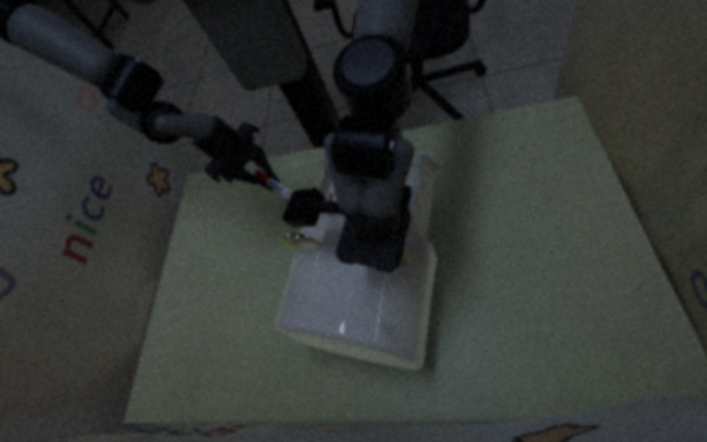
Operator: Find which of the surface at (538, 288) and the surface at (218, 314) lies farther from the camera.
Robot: The surface at (218, 314).
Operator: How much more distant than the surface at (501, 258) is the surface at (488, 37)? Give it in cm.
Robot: 125.7cm.
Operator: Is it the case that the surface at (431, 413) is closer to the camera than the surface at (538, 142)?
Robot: Yes.
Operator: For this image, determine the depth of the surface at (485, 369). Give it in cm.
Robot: 65.0cm.
